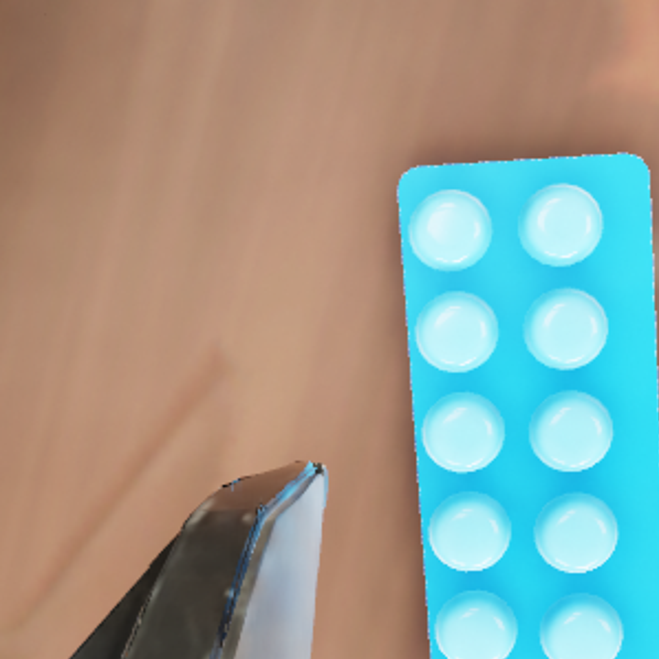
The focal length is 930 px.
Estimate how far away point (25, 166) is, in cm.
16.1
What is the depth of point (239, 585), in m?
0.07
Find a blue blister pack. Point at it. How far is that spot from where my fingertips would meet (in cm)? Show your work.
Where the fingertips would meet: at (555, 469), depth ≈ 10.9 cm
Blue blister pack: at (530, 247), depth ≈ 15.2 cm
Ahead = object depth − fingertip depth = 15.2 − 10.9 = 4.3 cm
Right of the fingertips ≈ 0.2 cm
Down from the fingertips ≈ -3.0 cm
Total distance = √(ahead² + right² + down²) = √(4.3² + 0.2² + (-3.0)²) = 5.2 cm
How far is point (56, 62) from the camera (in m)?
0.16
